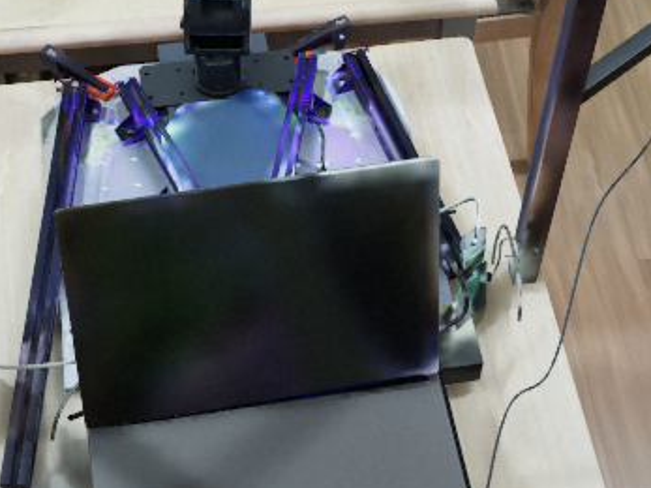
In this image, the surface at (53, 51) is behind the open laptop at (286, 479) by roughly 0.42 meters.
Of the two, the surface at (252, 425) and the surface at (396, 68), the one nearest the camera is the surface at (252, 425).
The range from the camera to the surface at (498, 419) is 1.71 meters.
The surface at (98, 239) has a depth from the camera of 1.45 meters.
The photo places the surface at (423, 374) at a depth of 1.58 meters.
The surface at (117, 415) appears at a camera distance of 1.54 meters.
